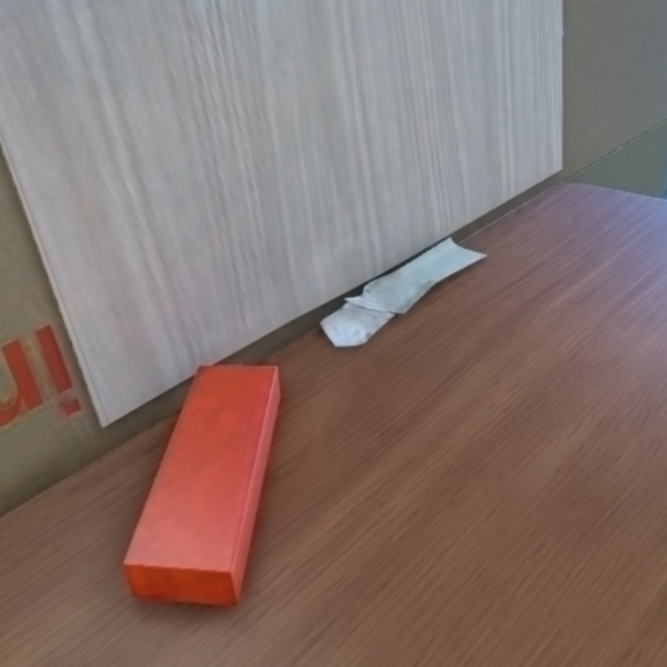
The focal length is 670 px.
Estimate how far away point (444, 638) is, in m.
0.155
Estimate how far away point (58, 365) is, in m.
0.212
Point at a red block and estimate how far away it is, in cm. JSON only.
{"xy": [205, 566], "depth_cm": 16.3}
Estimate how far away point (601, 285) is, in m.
0.275
